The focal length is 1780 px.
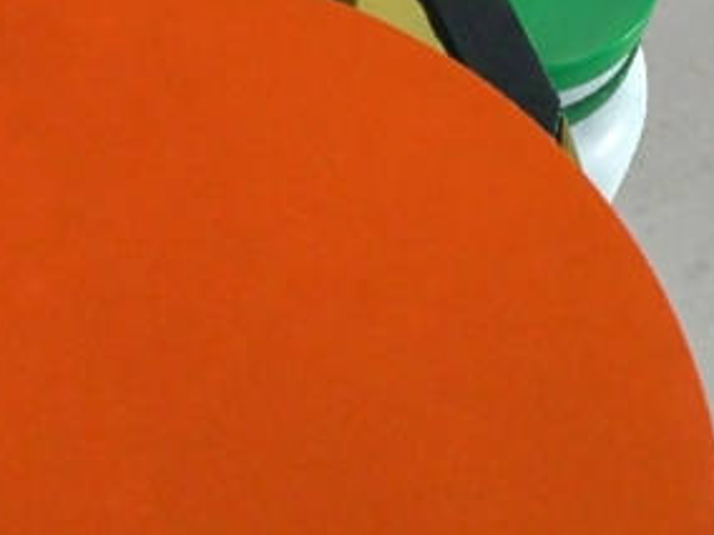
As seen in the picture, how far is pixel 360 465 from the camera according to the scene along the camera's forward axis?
69 millimetres

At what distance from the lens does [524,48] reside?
129mm

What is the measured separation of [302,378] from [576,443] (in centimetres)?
1.1

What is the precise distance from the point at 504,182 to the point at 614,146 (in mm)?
157

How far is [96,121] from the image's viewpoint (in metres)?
0.076

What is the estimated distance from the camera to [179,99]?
0.252 ft

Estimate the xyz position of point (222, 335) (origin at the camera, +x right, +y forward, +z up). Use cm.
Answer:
(-0.5, 7.1, -0.3)

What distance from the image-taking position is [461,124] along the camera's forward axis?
3.05 inches

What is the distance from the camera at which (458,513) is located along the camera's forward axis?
0.068 meters

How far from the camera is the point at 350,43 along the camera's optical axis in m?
0.079

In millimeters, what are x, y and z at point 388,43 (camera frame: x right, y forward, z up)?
(1, 79, 10)

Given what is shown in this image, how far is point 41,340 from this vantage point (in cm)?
7.1

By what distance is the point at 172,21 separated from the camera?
7.9 centimetres

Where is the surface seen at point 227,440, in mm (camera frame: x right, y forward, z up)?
(-5, 69, -7)

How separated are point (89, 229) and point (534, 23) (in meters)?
0.143
